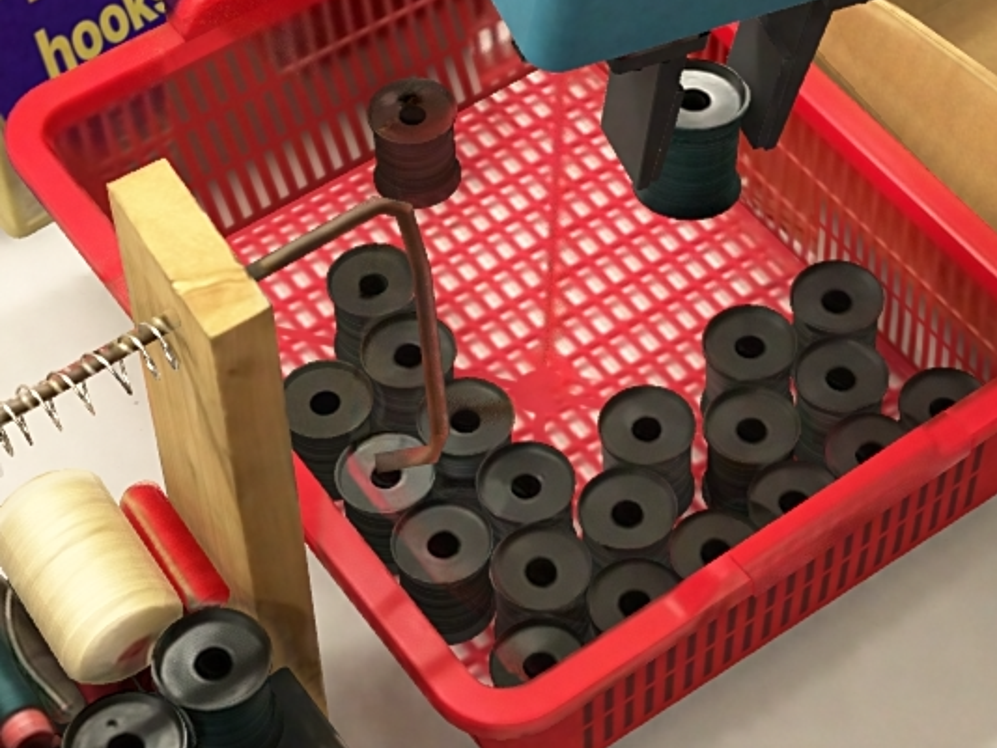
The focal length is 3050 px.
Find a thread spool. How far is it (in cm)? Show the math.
Pixel: (43, 536)
Endpoints: (27, 481), (143, 669)
Size in pixels = √((143 − 27)² + (669 − 481)²) = 221 px
Real size ≈ 5.8 cm
Depth = focal length × real size ÷ size in pixels = 3050 × 5.8 ÷ 221 = 80.0 cm
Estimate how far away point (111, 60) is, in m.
0.957
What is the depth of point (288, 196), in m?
1.028
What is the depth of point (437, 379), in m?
0.779
